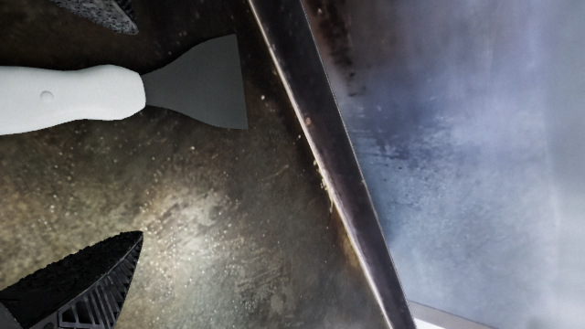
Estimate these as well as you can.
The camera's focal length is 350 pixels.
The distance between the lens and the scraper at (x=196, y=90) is 0.34 m.
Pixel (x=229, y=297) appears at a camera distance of 0.39 m.
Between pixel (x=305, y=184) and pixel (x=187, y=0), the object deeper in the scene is pixel (x=305, y=184).
